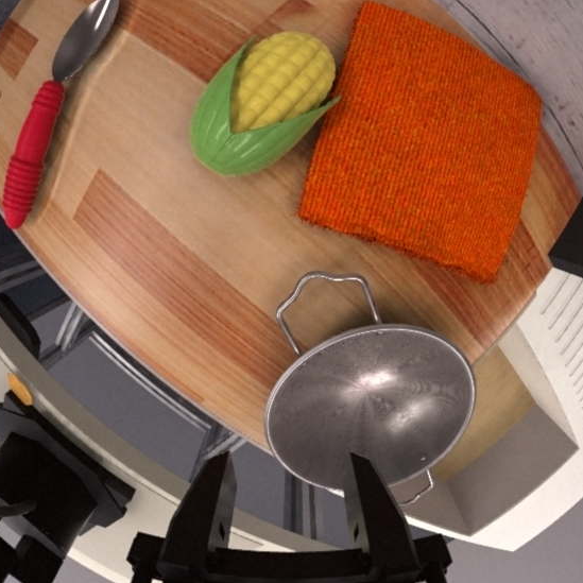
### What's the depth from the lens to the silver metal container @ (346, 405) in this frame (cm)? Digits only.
15.6

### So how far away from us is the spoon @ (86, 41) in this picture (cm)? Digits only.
9.7

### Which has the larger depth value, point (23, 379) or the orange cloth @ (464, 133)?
point (23, 379)

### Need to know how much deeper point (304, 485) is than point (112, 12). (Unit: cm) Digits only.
28.7

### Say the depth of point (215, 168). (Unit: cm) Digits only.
9.6

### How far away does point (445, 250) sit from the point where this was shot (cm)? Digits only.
12.1

